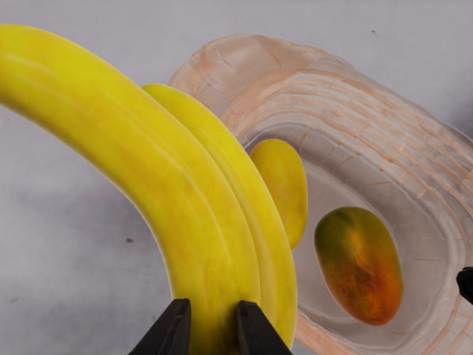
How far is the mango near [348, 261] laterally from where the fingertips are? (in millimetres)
Right 116 millimetres

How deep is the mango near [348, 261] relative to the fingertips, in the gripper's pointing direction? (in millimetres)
About 118 millimetres

